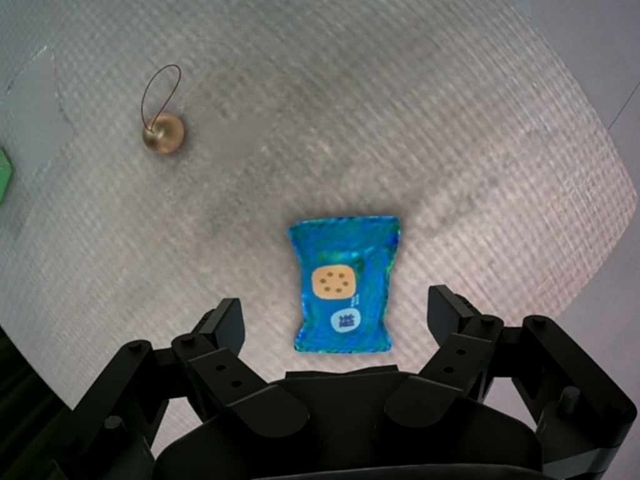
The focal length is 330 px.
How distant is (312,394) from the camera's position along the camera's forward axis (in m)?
0.07

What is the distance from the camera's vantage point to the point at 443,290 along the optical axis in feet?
0.43

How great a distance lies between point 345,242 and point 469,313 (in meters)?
0.12

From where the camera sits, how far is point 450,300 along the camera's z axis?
123mm

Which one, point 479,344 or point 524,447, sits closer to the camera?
point 524,447

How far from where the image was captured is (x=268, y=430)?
0.05 m

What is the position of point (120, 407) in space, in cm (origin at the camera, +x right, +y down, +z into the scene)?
(-5.3, 4.4, 6.9)

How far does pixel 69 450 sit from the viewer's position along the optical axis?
0.05m

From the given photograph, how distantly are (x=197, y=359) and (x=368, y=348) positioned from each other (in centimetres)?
18.0

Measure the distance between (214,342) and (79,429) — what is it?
0.193ft

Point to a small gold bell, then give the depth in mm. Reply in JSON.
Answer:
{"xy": [169, 137], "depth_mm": 203}

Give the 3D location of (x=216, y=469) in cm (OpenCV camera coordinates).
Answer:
(-2.0, 4.4, 5.1)

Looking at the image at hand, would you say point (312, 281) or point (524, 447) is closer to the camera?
point (524, 447)

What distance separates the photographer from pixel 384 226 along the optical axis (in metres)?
0.22

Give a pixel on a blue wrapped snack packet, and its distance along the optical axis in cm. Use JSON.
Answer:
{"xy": [356, 310], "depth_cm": 22.1}

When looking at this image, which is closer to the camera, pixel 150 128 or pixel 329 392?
pixel 329 392

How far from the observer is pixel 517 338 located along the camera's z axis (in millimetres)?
95

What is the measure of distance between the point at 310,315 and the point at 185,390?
0.14 m

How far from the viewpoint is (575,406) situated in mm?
56
